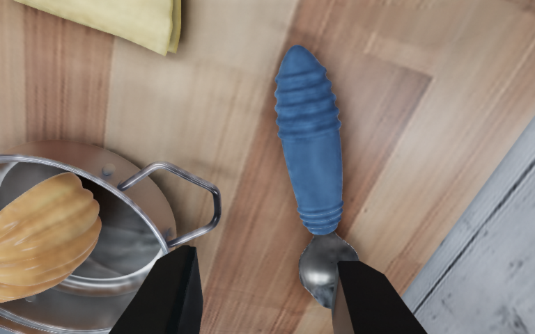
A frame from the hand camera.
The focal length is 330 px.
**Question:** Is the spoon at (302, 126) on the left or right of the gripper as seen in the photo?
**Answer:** Right, judging by the image.

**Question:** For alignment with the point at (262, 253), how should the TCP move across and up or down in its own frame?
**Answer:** Move the gripper 0.002 meters to the left and 0.041 meters down.

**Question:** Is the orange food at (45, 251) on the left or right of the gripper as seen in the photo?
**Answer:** Left, judging by the image.

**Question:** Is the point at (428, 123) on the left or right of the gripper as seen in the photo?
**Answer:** Right, judging by the image.

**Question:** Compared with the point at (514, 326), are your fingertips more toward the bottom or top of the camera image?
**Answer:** The fingertips are nearer the top of the camera image than the point at (514, 326).

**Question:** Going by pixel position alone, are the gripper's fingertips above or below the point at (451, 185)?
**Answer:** The gripper's fingertips appear below the point at (451, 185) in the picture.

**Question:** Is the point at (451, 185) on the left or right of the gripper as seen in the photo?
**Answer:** Right, judging by the image.

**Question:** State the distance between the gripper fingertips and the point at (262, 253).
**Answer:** Something like 0.070 meters.

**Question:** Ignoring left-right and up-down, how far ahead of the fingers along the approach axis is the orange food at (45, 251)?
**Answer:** Roughly 0.016 meters ahead of the tips.

